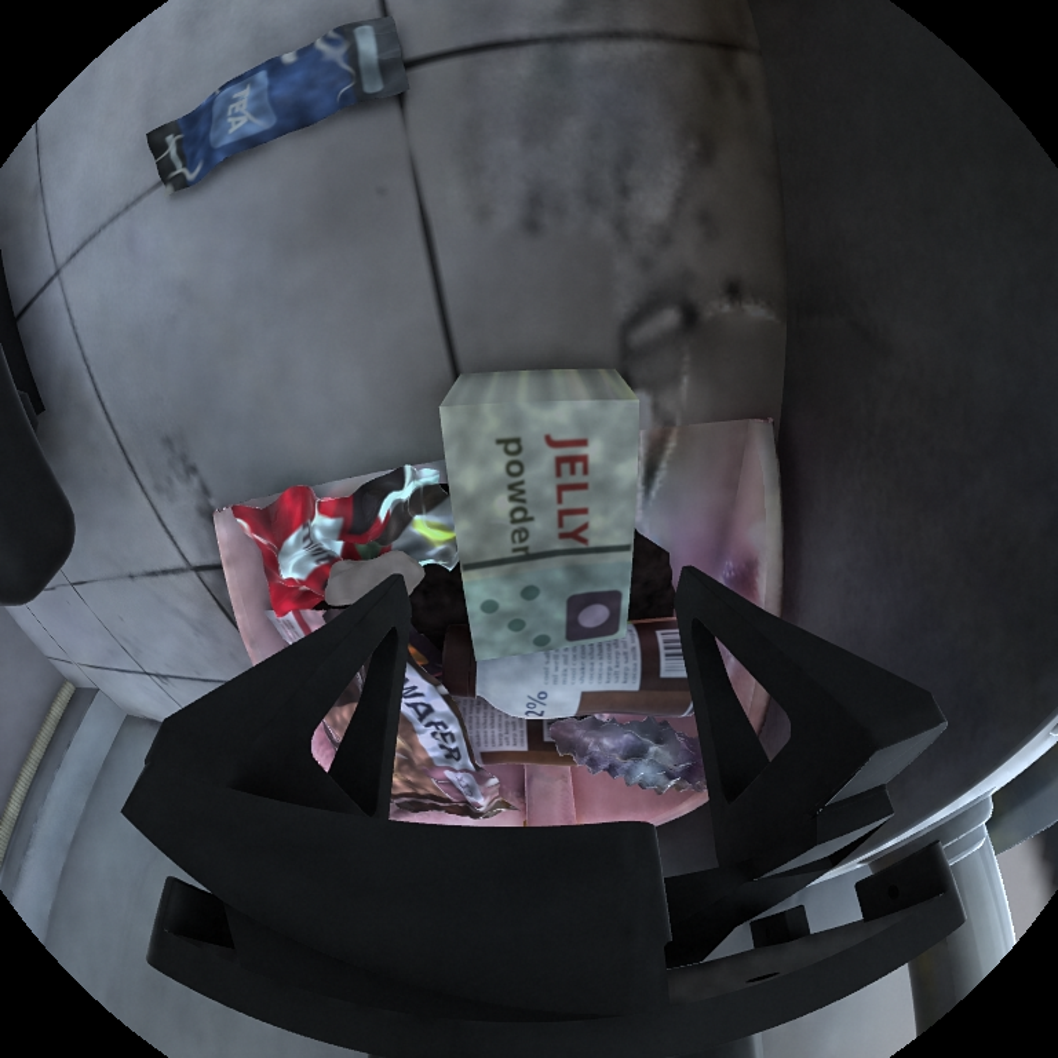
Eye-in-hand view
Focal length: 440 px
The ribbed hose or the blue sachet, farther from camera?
I think the ribbed hose.
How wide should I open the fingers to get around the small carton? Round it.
The small carton: about 0.06 m.
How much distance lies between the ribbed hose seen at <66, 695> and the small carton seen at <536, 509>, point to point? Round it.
Roughly 0.74 m.
